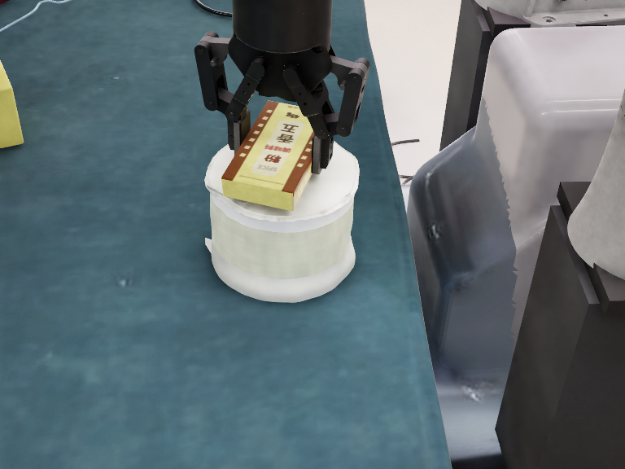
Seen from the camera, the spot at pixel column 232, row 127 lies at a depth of 31 inches.
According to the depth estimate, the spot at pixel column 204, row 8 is 49 inches from the camera.
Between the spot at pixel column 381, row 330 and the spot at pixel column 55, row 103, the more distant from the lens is the spot at pixel column 55, row 103.
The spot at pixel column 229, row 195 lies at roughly 30 inches from the camera.
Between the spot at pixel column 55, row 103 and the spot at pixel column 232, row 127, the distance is 14 inches.
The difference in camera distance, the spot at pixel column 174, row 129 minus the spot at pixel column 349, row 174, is 8 inches.
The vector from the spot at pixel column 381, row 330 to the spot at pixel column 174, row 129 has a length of 14 inches.
